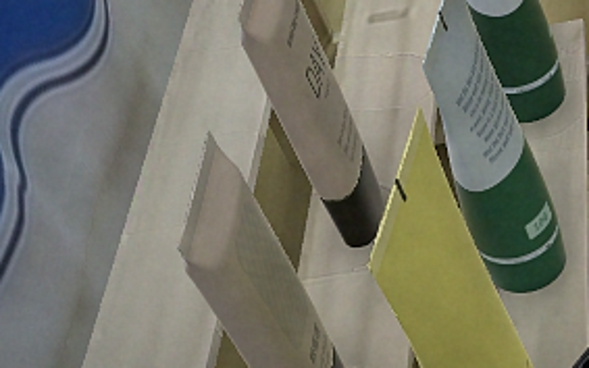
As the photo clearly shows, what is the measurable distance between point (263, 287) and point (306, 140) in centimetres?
8.8

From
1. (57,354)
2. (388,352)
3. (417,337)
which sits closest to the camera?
(417,337)

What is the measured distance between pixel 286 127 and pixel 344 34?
152 millimetres

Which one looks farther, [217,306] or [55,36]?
[55,36]

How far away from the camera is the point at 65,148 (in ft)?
1.799

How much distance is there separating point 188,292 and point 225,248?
0.097 m

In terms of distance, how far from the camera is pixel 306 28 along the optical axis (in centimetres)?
44.4

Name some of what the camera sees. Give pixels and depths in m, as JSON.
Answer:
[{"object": "beige cream tube", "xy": [275, 40], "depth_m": 0.418}, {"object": "beige cosmetic tube", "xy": [236, 246], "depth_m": 0.360}]

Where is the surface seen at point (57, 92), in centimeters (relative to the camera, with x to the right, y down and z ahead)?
(-9.9, -3.8, 54.3)

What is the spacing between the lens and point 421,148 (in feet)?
1.182

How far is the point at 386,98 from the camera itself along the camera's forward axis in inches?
21.42

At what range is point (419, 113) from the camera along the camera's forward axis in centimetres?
36.0

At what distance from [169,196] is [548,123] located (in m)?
0.175

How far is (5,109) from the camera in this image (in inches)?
20.24

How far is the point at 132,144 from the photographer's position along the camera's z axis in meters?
0.592

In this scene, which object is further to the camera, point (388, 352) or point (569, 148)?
point (569, 148)

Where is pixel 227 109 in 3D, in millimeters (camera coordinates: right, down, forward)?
(-26, -30, 512)

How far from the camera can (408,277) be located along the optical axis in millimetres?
344
